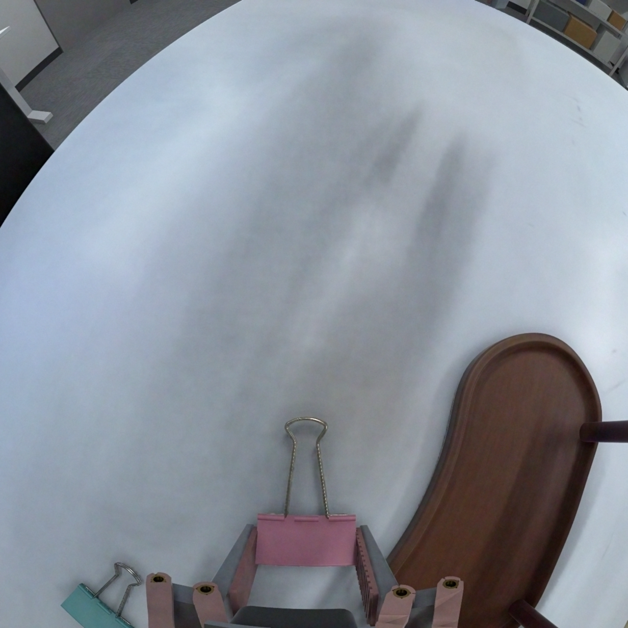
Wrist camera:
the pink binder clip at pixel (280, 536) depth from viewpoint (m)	0.135
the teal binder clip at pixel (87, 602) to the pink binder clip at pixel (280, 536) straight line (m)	0.174
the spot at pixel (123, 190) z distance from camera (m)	0.220
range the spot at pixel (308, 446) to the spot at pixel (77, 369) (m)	0.164
